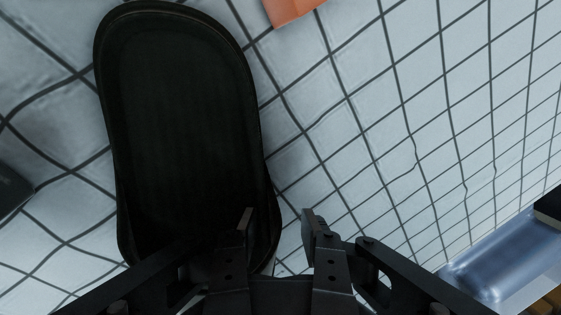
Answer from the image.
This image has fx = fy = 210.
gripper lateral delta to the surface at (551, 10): Right: 25.2 centimetres
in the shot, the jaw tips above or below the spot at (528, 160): Below
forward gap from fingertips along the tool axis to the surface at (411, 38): 3.8 centimetres
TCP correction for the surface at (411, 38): Right: 10.6 centimetres; up: 13.8 centimetres
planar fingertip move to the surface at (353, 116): Right: 6.5 centimetres; up: 7.7 centimetres
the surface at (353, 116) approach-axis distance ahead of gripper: 4.5 centimetres
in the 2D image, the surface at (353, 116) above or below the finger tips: Above
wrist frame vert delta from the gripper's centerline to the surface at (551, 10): Up: 17.5 centimetres
